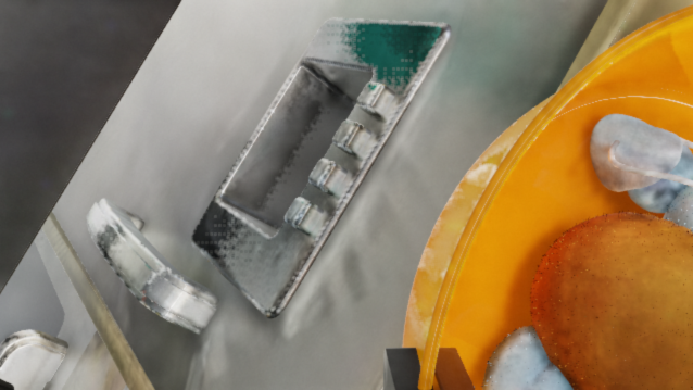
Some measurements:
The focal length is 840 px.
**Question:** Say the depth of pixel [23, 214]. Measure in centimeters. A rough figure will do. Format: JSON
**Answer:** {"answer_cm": 21}

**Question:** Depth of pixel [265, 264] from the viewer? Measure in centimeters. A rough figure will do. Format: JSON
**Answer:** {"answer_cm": 34}

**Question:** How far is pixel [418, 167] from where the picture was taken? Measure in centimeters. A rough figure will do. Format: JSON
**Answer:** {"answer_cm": 30}

